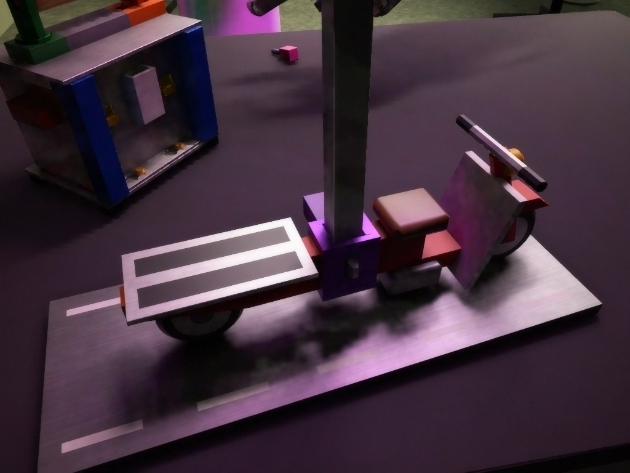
- the magenta cube at (289, 52) observed depth (cm): 57.5
- the green bracket at (35, 32) observed depth (cm): 31.2
- pixel (443, 50) observed depth (cm): 61.5
- pixel (471, 108) observed depth (cm): 49.7
- pixel (117, 255) observed depth (cm): 34.0
